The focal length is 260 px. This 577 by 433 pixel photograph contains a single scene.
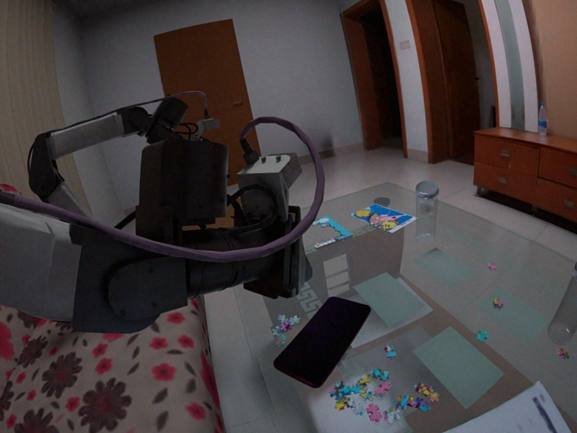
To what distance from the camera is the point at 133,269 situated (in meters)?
0.13

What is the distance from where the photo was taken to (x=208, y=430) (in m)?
0.31

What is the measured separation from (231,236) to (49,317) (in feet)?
0.52

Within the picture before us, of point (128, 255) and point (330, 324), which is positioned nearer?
point (128, 255)

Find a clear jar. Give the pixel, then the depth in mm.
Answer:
(422, 216), 516 mm

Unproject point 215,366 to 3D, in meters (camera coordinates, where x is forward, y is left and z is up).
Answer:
(0.809, 0.263, -0.541)

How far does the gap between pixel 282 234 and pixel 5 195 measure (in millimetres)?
231

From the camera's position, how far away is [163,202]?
0.17 m

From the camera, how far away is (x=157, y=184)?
6.48 inches

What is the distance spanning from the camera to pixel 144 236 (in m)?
0.18

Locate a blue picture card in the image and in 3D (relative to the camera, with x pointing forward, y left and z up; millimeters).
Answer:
(388, 223), at (657, -266, -20)

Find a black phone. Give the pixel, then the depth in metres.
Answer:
(306, 359), 0.328 metres

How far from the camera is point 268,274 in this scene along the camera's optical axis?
265mm

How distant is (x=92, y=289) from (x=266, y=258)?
161 mm

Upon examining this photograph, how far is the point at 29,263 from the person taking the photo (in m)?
0.08

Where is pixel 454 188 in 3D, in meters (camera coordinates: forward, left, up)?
(1.819, -1.354, 0.226)

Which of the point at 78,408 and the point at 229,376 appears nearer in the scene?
the point at 78,408

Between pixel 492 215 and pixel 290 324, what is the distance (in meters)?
1.60

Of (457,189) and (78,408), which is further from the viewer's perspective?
(457,189)

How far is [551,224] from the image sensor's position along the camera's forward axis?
3.370 ft
